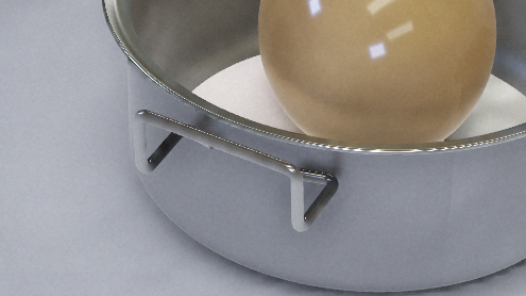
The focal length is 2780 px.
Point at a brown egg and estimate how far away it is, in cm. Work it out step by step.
Pixel: (403, 50)
Endpoints: (258, 20), (496, 20)
Span in pixels = 496 - 258 = 238 px
Physical span ≈ 4.4 cm
Depth = focal length * physical span / span in pixels = 2780 * 4.4 / 238 = 51.4 cm
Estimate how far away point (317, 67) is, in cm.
50.3
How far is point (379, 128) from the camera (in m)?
0.505
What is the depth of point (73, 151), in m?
0.532
